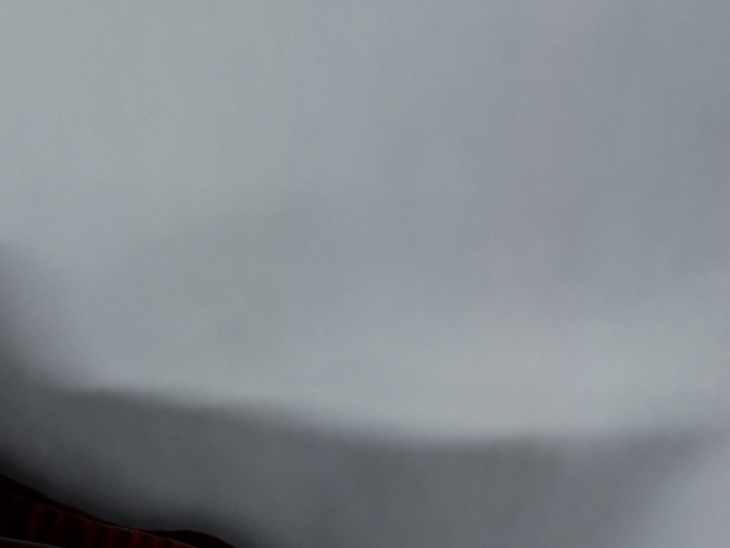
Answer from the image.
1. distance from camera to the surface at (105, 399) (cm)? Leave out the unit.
20
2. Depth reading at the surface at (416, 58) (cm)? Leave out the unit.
19
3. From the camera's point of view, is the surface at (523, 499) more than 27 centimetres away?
No
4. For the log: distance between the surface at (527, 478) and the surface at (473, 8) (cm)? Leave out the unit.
7
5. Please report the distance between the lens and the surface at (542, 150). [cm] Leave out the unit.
20
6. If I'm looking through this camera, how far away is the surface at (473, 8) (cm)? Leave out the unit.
19
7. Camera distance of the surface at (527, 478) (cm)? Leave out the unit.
20
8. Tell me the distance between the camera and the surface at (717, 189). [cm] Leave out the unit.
20
